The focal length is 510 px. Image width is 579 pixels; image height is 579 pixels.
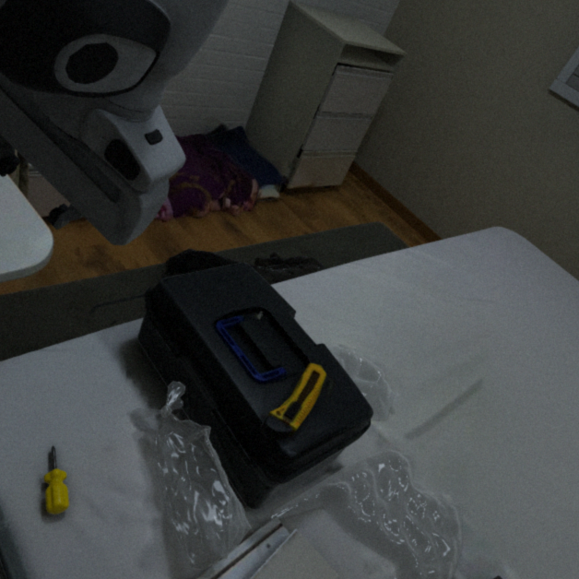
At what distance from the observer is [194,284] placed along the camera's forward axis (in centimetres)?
79.3

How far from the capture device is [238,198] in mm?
2415

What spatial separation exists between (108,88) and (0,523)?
508 mm

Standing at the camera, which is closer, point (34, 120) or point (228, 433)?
point (34, 120)

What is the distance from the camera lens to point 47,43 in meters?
0.272

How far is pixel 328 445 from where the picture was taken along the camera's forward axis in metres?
0.685

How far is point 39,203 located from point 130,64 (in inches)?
66.12

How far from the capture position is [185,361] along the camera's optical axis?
73.8 cm

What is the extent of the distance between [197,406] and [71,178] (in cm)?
40.5

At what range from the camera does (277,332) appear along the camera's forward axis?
80.4 cm

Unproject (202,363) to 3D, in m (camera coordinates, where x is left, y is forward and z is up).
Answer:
(0.123, 0.714, -0.105)

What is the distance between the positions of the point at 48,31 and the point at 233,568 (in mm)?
602

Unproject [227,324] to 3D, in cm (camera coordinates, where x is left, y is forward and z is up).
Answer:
(9.3, 75.4, -5.3)

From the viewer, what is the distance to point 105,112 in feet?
1.255

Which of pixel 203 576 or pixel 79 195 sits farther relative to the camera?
pixel 203 576

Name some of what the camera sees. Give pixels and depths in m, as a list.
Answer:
- yellow utility knife (295, 407): 0.658 m
- large clear plastic bag (201, 517): 0.582 m
- short yellow handled screwdriver (61, 495): 0.603 m
- crumpled clear plastic wrap (380, 522): 0.741 m

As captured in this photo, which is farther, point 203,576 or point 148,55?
point 203,576

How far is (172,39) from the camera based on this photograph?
0.349 m
